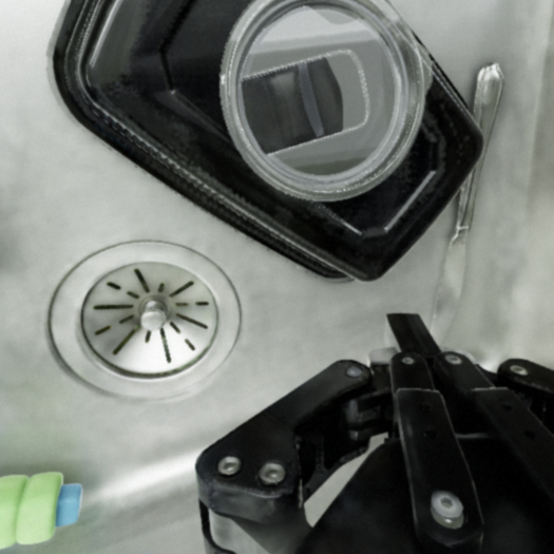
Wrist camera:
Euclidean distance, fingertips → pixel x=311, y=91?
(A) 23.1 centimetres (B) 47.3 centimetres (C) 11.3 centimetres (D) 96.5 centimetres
C
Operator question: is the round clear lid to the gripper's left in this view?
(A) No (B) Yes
B
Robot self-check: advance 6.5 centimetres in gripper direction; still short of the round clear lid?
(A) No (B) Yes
A
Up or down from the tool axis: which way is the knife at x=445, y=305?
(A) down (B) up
A
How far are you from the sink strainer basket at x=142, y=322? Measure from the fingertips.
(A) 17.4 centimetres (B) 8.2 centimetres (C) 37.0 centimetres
A
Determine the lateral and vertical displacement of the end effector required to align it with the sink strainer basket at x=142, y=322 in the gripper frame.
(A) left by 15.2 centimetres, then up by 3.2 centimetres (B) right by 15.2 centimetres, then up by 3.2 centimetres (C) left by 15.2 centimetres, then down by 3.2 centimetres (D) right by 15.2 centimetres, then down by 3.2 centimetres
C
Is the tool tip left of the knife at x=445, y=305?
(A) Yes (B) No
A
